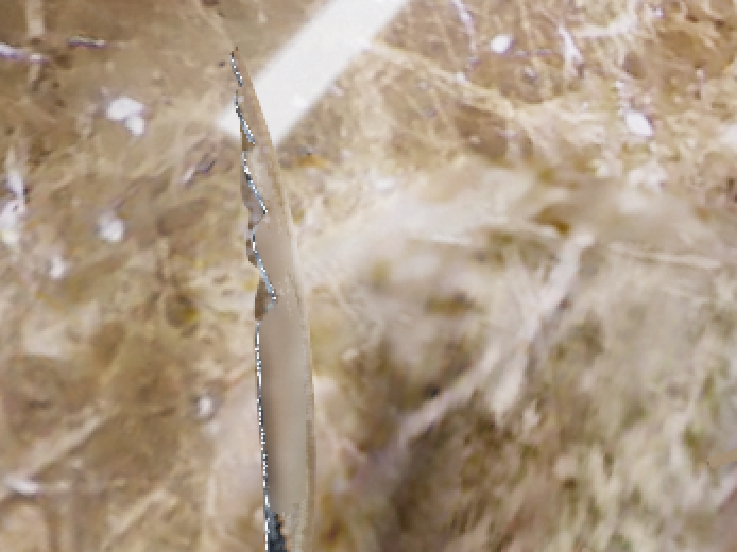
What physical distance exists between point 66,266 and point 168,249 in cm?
1.9

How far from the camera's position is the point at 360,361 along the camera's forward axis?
0.801 feet

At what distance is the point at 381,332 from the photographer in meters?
0.248

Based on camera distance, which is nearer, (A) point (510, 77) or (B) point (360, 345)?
(B) point (360, 345)

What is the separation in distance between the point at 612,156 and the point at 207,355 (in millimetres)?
92

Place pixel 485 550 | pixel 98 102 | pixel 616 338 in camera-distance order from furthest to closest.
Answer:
pixel 98 102 → pixel 616 338 → pixel 485 550

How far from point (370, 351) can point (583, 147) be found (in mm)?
65

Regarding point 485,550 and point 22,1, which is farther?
point 22,1

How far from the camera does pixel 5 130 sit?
0.873 feet

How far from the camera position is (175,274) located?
0.823ft

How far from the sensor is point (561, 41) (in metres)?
0.293

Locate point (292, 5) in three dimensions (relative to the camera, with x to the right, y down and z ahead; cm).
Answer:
(-1.6, -5.7, 29.3)

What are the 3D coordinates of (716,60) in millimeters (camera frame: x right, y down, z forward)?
(72, -45, 294)

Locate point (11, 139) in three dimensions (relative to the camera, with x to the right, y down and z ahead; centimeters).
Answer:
(-6.9, -2.6, 26.5)

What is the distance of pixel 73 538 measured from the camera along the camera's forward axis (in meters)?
0.220

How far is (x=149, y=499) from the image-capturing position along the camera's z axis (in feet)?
0.739

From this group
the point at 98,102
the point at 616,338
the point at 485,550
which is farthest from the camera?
the point at 98,102

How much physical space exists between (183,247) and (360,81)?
0.054 meters

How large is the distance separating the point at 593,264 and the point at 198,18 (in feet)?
0.317

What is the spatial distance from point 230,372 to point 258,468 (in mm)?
19

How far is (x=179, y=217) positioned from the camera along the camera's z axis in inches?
10.17

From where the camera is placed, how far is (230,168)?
0.873 ft

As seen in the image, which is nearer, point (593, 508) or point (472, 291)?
point (593, 508)
